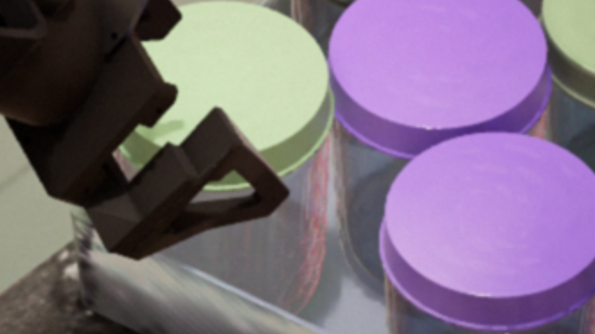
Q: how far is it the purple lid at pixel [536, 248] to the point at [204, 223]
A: About 0.16 metres.
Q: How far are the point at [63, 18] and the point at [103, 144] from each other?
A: About 0.05 metres.
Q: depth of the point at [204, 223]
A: About 1.77 metres.
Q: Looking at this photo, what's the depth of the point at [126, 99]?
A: About 1.73 metres.
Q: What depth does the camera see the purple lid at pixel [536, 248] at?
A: About 1.86 metres.
